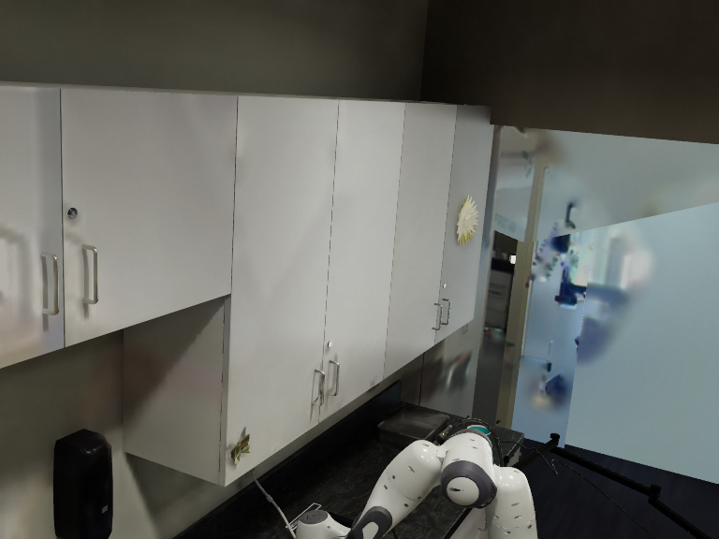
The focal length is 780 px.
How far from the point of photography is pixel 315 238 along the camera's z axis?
2040mm

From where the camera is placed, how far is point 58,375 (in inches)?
69.13

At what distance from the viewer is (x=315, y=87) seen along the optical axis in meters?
2.53

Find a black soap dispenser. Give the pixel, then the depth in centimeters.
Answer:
(83, 460), 174.6 centimeters

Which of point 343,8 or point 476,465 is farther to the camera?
point 343,8

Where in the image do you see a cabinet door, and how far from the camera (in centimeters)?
(276, 133), 180.0 centimeters

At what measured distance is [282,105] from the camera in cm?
180.1

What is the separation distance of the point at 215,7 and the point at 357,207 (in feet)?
2.15

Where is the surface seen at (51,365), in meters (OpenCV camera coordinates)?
(-0.685, 0.214, 1.734)

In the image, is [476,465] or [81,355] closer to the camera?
[476,465]

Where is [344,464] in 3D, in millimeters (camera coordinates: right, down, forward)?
(-55, 744, 2968)

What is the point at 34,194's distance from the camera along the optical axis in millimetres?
1224

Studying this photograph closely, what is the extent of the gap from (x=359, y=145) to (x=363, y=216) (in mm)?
215

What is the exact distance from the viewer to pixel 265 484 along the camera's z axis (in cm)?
262.8

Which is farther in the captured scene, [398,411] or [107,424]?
[398,411]

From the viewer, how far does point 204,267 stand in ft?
5.39

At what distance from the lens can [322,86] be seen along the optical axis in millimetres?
2569

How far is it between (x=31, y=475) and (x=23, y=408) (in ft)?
0.55

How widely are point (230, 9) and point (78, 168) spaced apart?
956 millimetres
